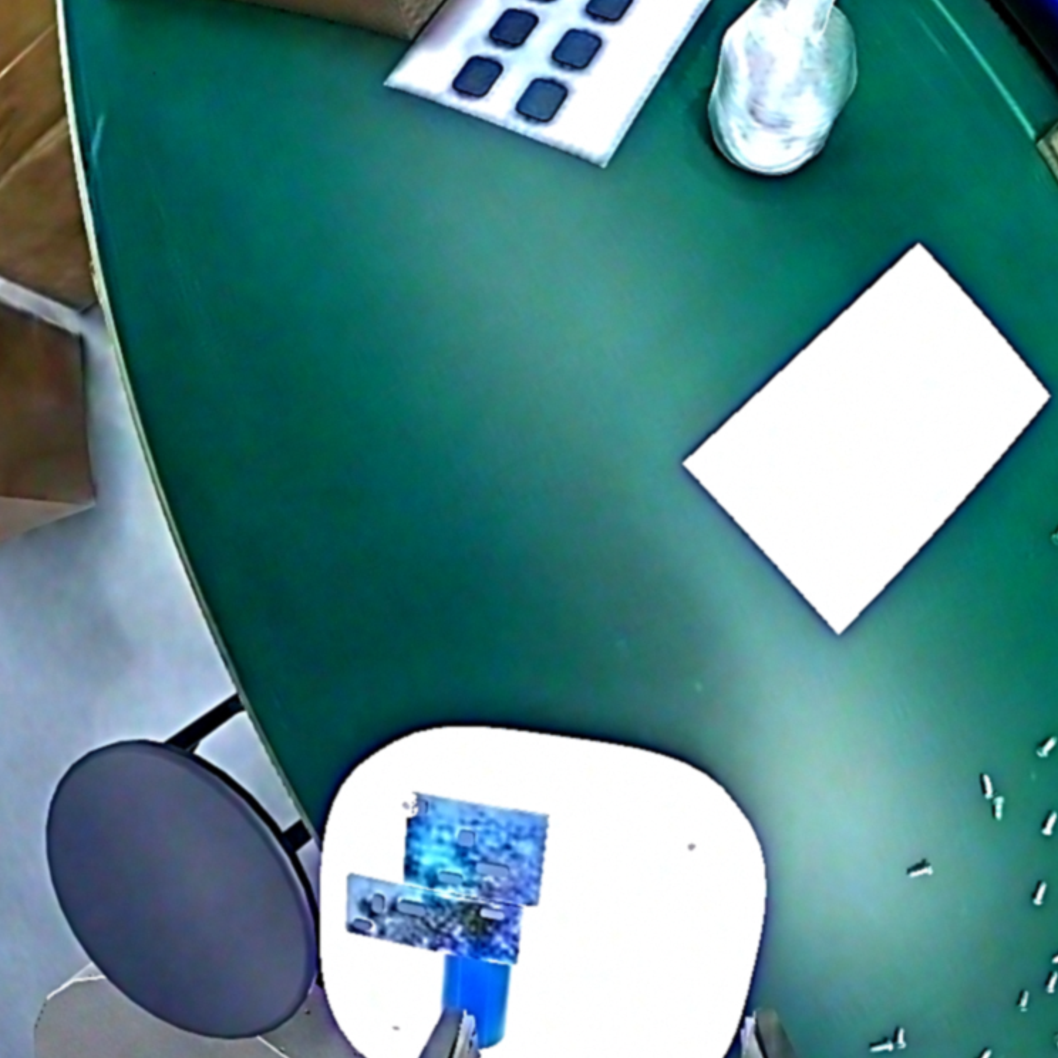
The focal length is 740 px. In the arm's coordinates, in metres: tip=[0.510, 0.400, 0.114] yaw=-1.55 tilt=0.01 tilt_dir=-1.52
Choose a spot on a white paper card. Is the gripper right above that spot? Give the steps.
White paper card: at (815, 495)
Where the gripper would land: (609, 939)
Gap right in the picture ~ 0.055 m
Gap up in the picture ~ 0.122 m
Picture right, in the arm's axes = (cos(yaw), sin(yaw)) = (cos(-1.55), sin(-1.55)) = (0.021, -1.000)
Picture up, in the arm's axes = (-sin(yaw), cos(yaw)) = (1.000, 0.021)
Move = gap right * picture right + gap up * picture up = 0.055 * (0.021, -1.000) + 0.122 * (1.000, 0.021) = (0.123, -0.052) m
Goal = tip + move = (0.510, 0.400) + (0.123, -0.052) = (0.633, 0.348) m
Distance to move = sqrt(0.123**2 + (-0.052)**2) = 0.134 m
Lined up (within 0.02 m)? 0.134 >= 0.02, so no
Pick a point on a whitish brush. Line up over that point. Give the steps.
Whitish brush: at (801, 100)
Where the gripper would land: (609, 939)
Gap right in the picture ~ 0.046 m
Gap up in the picture ~ 0.213 m
Picture right, in the arm's axes = (cos(yaw), sin(yaw)) = (cos(-1.55), sin(-1.55)) = (0.021, -1.000)
Picture up, in the arm's axes = (-sin(yaw), cos(yaw)) = (1.000, 0.021)
Move = gap right * picture right + gap up * picture up = 0.046 * (0.021, -1.000) + 0.213 * (1.000, 0.021) = (0.214, -0.042) m
Goal = tip + move = (0.510, 0.400) + (0.214, -0.042) = (0.724, 0.358) m
Distance to move = sqrt(0.214**2 + (-0.042)**2) = 0.218 m
Lined up before the move (within 0.02 m)? 0.218 >= 0.02, so no
